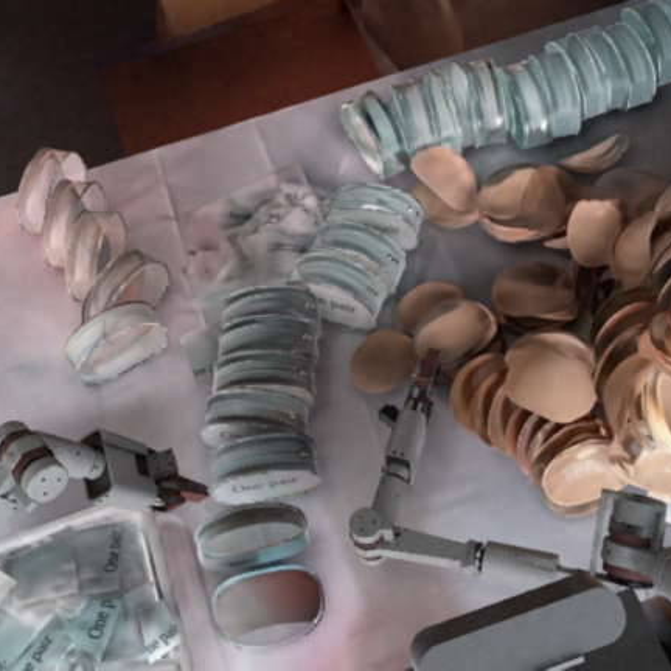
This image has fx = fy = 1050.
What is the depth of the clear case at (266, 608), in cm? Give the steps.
Actual size ≈ 16.4 cm
Edges: (214, 620), (324, 596)
Size in the image = √((324 - 214)² + (620 - 596)²) = 113 px
Distance = focal length × actual size / size in the image = 1050 × 16.4 / 113 = 152.4 cm
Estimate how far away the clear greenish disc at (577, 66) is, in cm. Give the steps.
Actual size ≈ 15.4 cm
Edges: (562, 38), (603, 113)
Size in the image = √((603 - 562)² + (113 - 38)²) = 85 px
Distance = focal length × actual size / size in the image = 1050 × 15.4 / 85 = 190.2 cm
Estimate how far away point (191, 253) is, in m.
1.846
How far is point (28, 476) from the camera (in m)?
1.073
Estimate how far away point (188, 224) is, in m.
1.881
